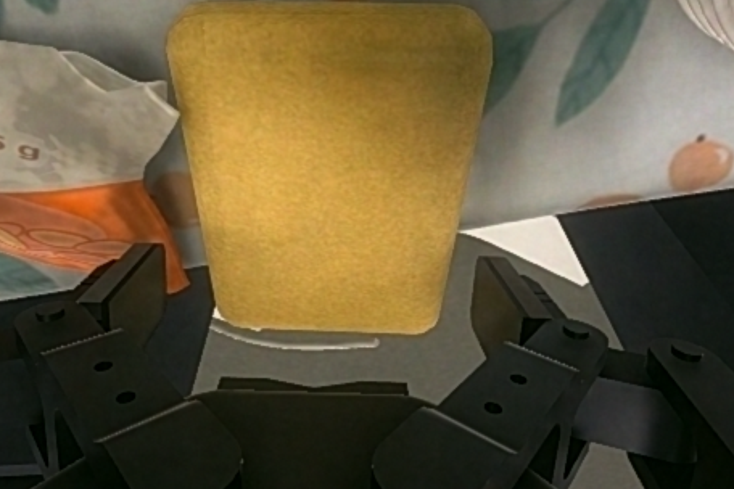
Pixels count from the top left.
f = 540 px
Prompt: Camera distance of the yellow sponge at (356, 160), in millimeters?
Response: 130

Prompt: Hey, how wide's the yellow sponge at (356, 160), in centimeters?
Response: 6.9

